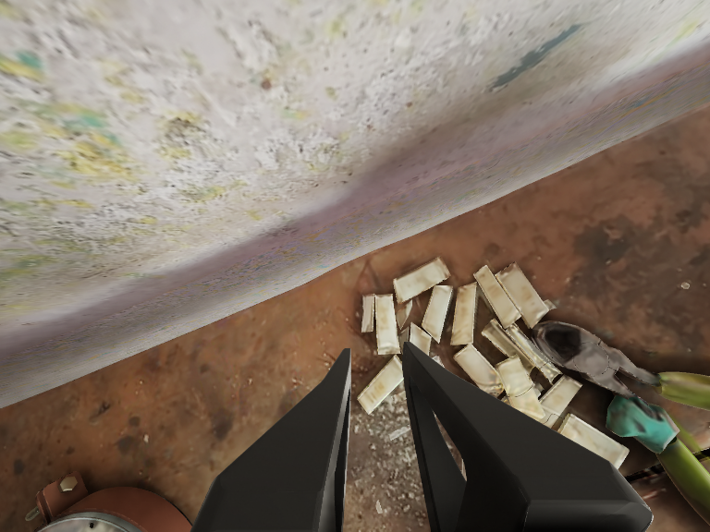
Move the jaws to point at the green handled pliers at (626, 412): how far each way?
[a] 146 mm right / 52 mm down [b] 146 mm right / 52 mm up [c] 146 mm left / 52 mm down [d] 146 mm left / 52 mm up
a
How much does the wrist need to advance for the fingertips to be even with the slot insulator at (383, 316)?
[a] 43 mm [b] 29 mm [c] 19 mm [d] 65 mm
d
Side offset from my fingertips to the slot insulator at (383, 316) in mm?
10 mm right
What distance separates the green handled pliers from the camera?
[a] 78 mm [b] 41 mm [c] 292 mm [d] 151 mm
d
Could you estimate how far the spot at (205, 184) is from the fingertips of the gripper?
[a] 77 mm [b] 513 mm [c] 272 mm [d] 144 mm
d
The spot at (216, 78) — how much sideways and how much up or down to line up?
[a] 66 mm left / 113 mm down [b] 66 mm right / 113 mm up [c] 66 mm right / 113 mm down [d] 66 mm left / 113 mm up
d
Camera view: the spot at (105, 292) left or right of the gripper?
[a] right [b] left
b
How far does the arm still need to advance before the fingertips are even with the spot at (216, 78)?
[a] 31 mm [b] 54 mm
a
